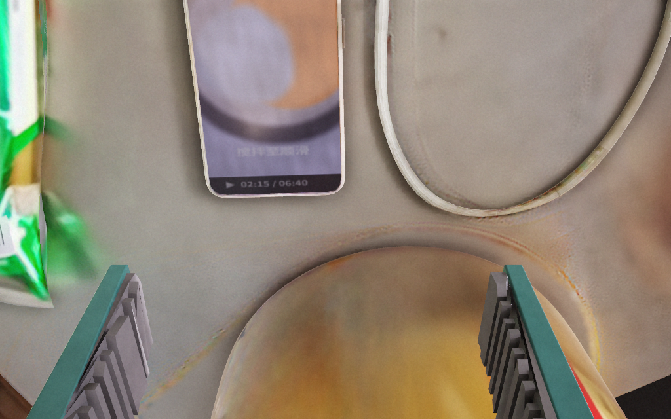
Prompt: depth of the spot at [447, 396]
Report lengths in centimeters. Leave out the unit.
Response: 24.2

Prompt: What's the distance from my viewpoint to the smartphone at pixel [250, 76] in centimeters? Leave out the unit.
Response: 31.4

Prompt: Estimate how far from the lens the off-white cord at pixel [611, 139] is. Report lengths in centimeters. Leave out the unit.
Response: 33.4

